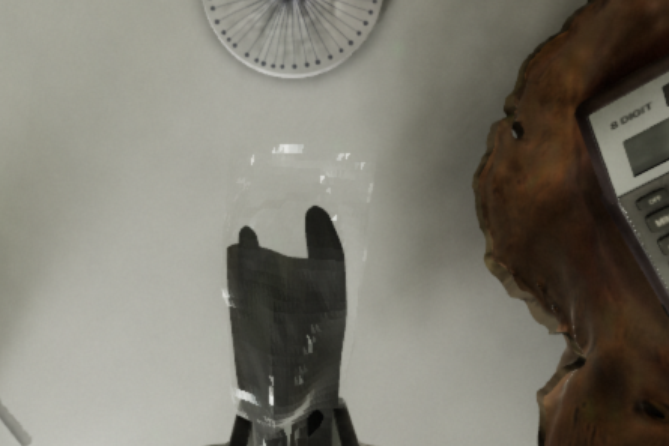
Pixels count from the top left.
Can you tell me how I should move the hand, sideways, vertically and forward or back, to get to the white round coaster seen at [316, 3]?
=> 14 mm right, then 206 mm up, then 28 mm forward
